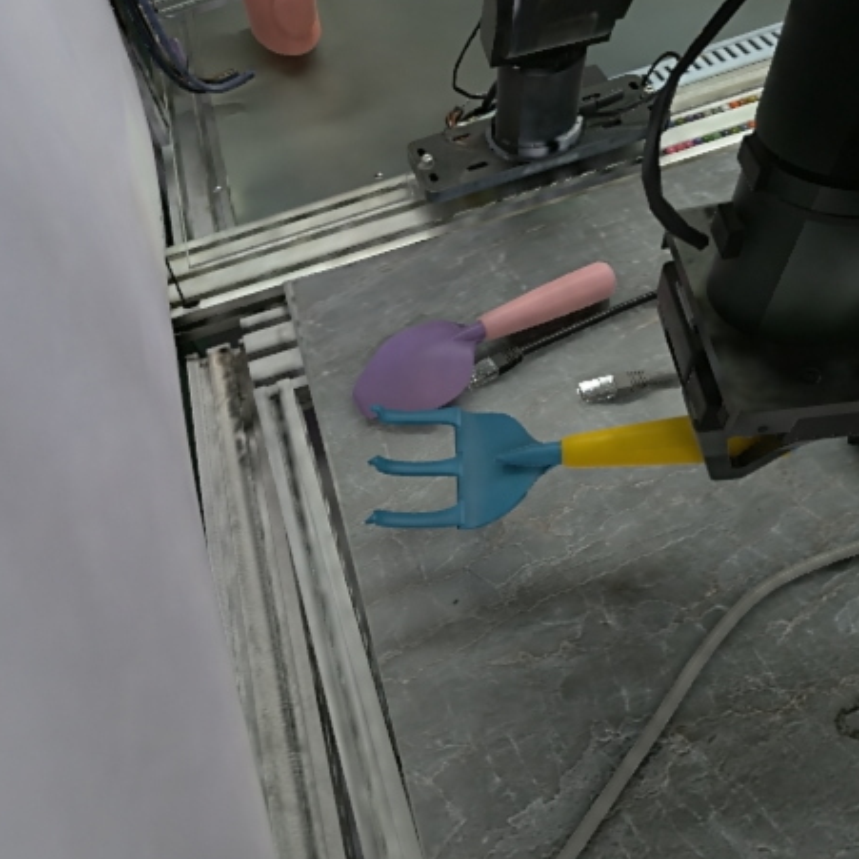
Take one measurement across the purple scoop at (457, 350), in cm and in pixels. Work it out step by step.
True size: about 19.6 cm
Endpoints: (354, 402), (612, 273)
Size in the image = sqrt((612 - 354)^2 + (402 - 273)^2) = 288 px
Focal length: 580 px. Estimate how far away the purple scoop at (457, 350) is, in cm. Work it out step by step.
Depth = focal length * true size / size in the image = 580 * 19.6 / 288 = 39.5 cm
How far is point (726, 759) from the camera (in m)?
0.283
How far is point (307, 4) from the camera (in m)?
0.551
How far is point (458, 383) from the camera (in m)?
0.381
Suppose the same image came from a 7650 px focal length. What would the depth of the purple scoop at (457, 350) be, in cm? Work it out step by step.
Depth = focal length * true size / size in the image = 7650 * 19.6 / 288 = 520.6 cm
